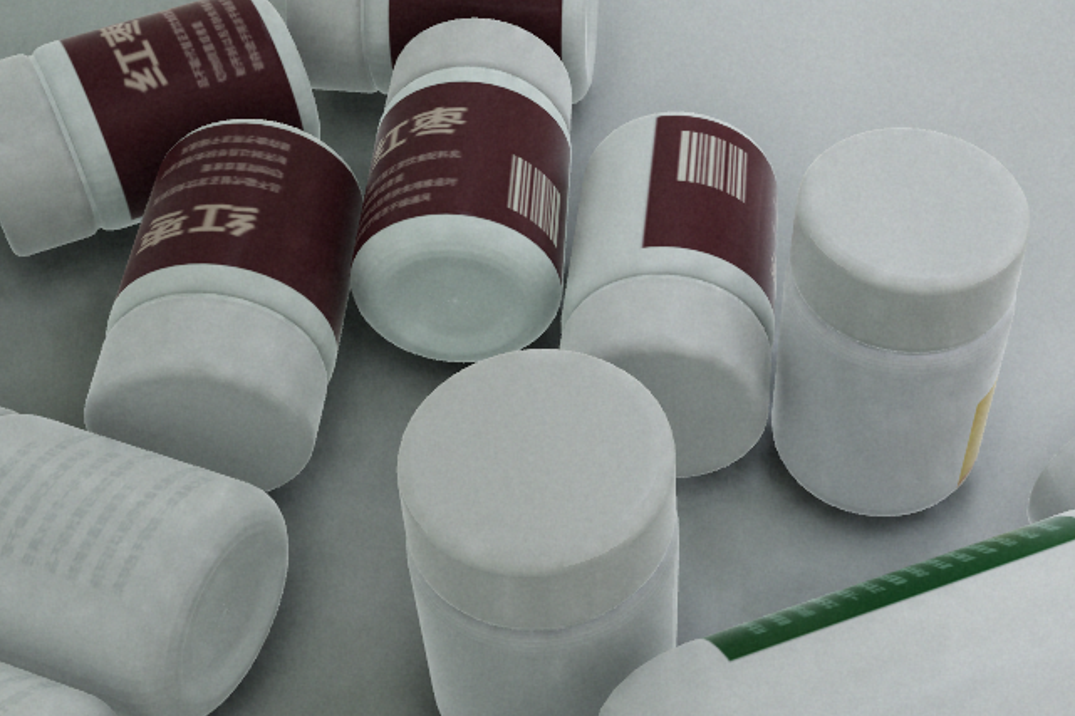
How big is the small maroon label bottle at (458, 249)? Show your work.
True size ≈ 4.9 cm
Opposite edges: (451, 361), (470, 67)
Apparent size = sqrt((470 - 451)^2 + (361 - 67)^2) = 295 px
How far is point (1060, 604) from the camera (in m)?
0.173
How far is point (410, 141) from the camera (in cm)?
24.6
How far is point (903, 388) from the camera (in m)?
0.212
